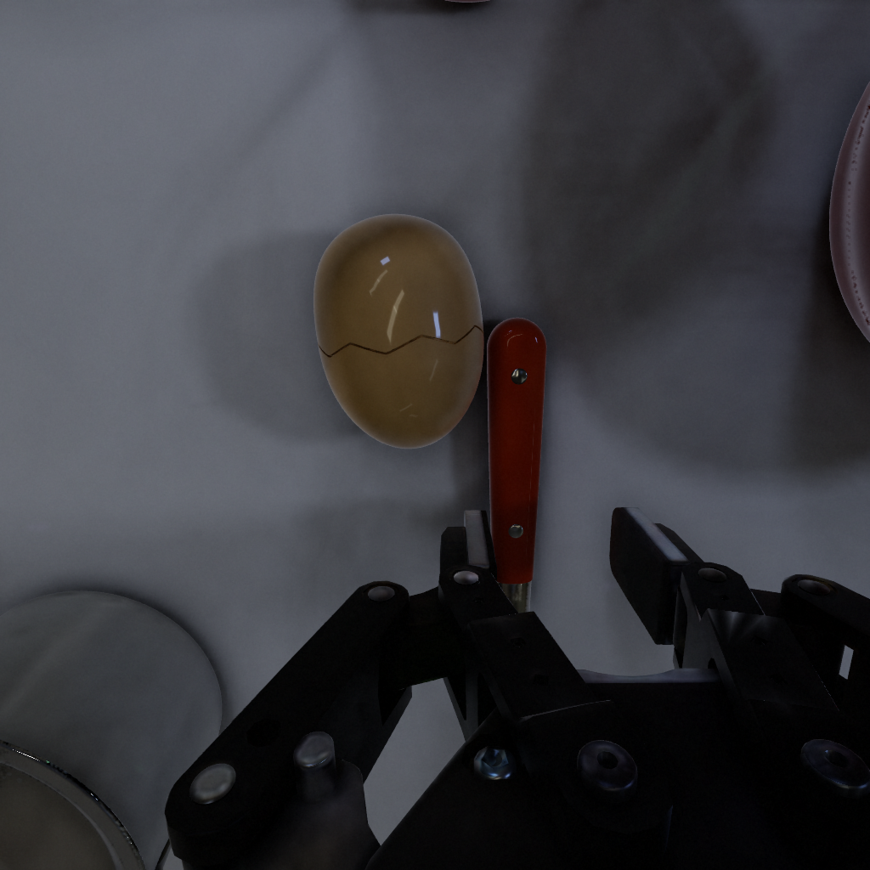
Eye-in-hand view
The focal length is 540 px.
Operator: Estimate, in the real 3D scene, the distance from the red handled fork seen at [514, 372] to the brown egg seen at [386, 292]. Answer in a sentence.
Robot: I'd say 2.0 in.
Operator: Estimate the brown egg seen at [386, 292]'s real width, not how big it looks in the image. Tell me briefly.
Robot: About 1.6 in, judging by the image.
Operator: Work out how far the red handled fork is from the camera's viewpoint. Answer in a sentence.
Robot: The depth is 6.3 in.
